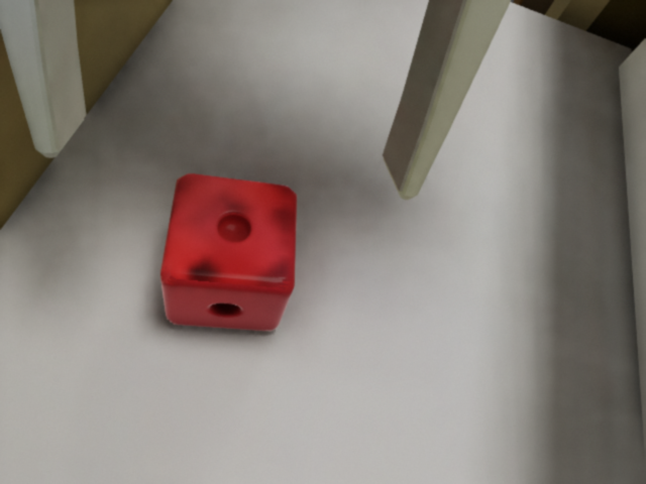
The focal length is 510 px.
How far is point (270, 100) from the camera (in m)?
0.210
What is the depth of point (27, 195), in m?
0.167
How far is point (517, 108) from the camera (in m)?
0.242
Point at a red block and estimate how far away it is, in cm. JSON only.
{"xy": [211, 277], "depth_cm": 12.9}
